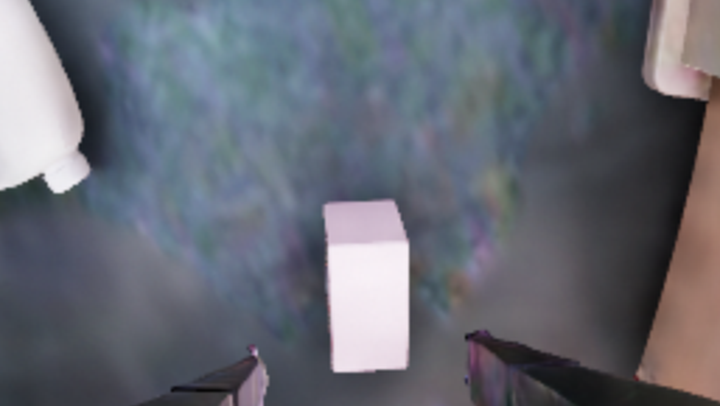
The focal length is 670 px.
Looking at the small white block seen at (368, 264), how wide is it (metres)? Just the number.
0.020
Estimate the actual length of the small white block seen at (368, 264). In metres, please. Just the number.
0.044
